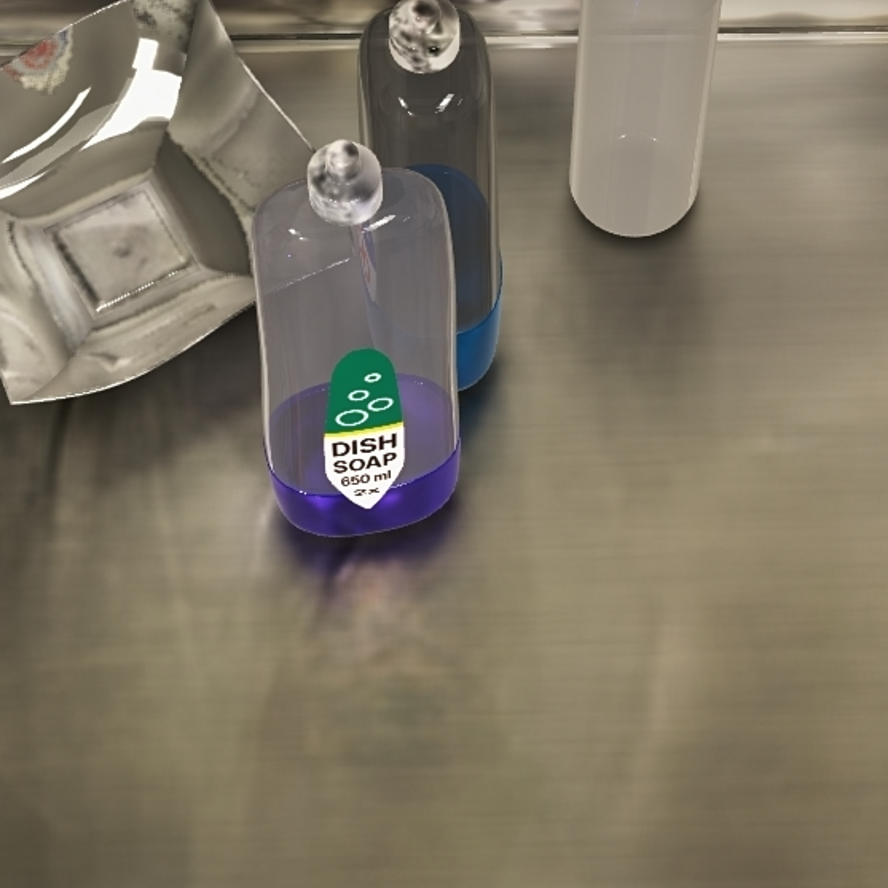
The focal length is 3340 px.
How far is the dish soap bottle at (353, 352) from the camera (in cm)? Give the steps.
Real size ≈ 8.0 cm
Edges: (261, 358), (455, 346)
Apparent size = √((455 − 261)² + (358 − 346)²) = 194 px
Depth = focal length × real size / apparent size = 3340 × 8.0 / 194 = 137.7 cm
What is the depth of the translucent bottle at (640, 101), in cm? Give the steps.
Real size ≈ 5.9 cm
Edges: (573, 97), (707, 105)
Apparent size = √((707 − 573)² + (105 − 97)²) = 134 px
Depth = focal length × real size / apparent size = 3340 × 5.9 / 134 = 147.1 cm
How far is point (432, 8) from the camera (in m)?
1.31
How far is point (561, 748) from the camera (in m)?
1.44
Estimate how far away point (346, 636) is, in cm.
146.5
